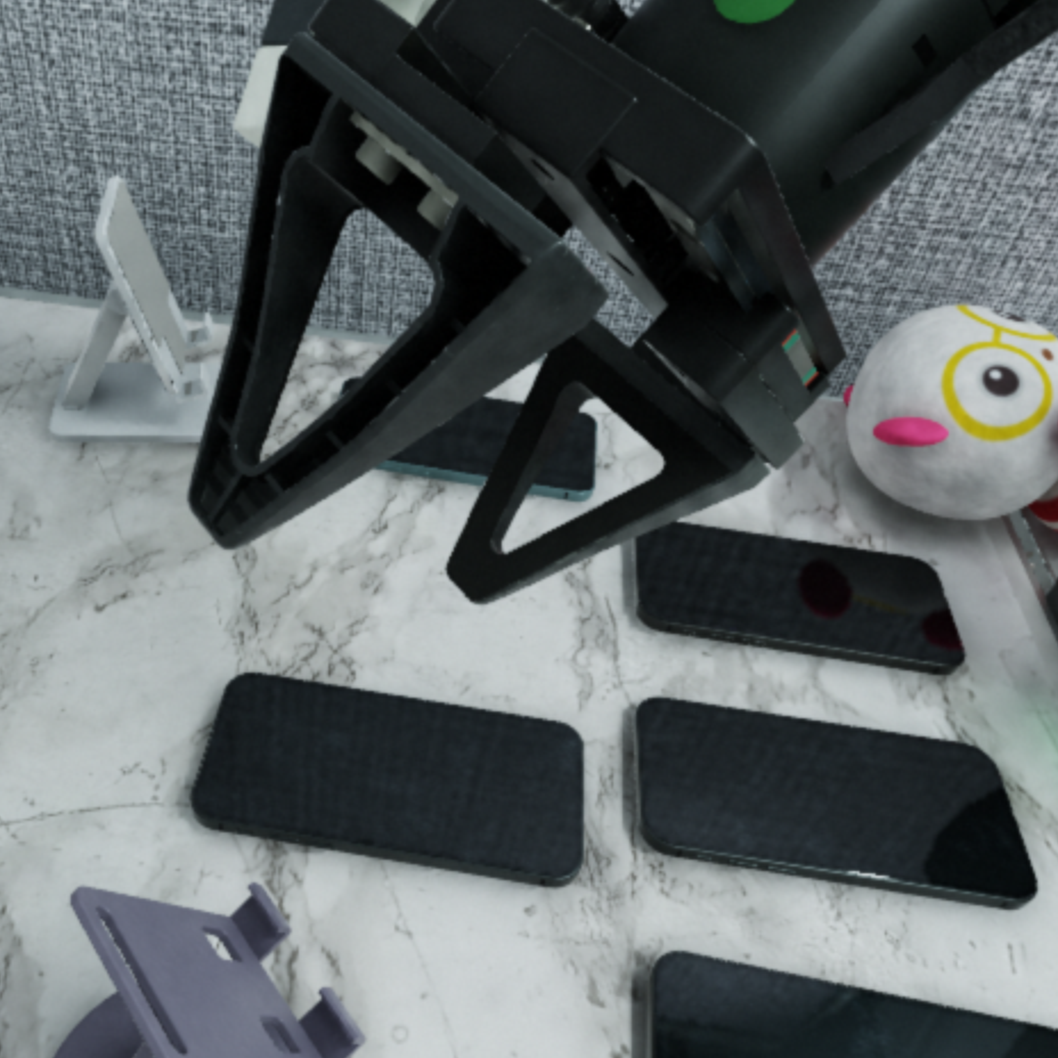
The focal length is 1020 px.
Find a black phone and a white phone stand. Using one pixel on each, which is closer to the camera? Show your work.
Black phone: pixel (432, 751), depth ≈ 40.0 cm
White phone stand: pixel (158, 411), depth ≈ 54.7 cm
Depths: 40.0 < 54.7
Closer to the camera: black phone
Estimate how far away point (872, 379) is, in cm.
51.6
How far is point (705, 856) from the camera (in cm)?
37.7
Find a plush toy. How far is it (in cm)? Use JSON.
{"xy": [967, 404], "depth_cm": 47.8}
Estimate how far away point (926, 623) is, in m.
0.468
